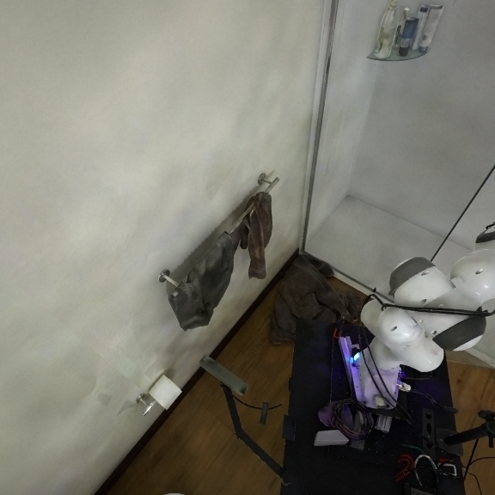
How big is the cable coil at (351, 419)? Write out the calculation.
Actual span ≈ 12.1 cm
Opposite edges: (344, 434), (360, 403)
Span in pixels = sqrt((360 - 344)^2 + (434 - 403)^2) = 35 px
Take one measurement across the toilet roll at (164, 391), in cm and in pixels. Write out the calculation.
Actual span ≈ 11.8 cm
Opposite edges: (155, 383), (174, 400)
Span in pixels = sqrt((174 - 155)^2 + (400 - 383)^2) = 25 px
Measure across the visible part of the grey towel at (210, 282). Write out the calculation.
Actual span ≈ 33.3 cm
Opposite edges: (177, 321), (233, 257)
Span in pixels = sqrt((233 - 177)^2 + (321 - 257)^2) = 85 px
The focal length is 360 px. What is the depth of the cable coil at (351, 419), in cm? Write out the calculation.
Distance = focal length * actual span / span in pixels = 360 * 12.1 / 35 = 124.5 cm
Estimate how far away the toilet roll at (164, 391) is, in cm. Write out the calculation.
Distance = focal length * actual span / span in pixels = 360 * 11.8 / 25 = 169.9 cm
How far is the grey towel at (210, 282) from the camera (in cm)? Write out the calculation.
Distance = focal length * actual span / span in pixels = 360 * 33.3 / 85 = 141.0 cm
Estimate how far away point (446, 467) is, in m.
1.206
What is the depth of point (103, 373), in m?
1.299
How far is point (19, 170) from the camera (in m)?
0.701
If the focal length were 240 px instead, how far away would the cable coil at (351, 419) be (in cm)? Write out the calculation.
Distance = focal length * actual span / span in pixels = 240 * 12.1 / 35 = 83.0 cm
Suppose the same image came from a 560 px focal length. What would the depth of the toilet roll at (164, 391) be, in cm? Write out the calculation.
Distance = focal length * actual span / span in pixels = 560 * 11.8 / 25 = 264.3 cm
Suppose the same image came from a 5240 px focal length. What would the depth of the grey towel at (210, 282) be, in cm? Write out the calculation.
Distance = focal length * actual span / span in pixels = 5240 * 33.3 / 85 = 2052.8 cm
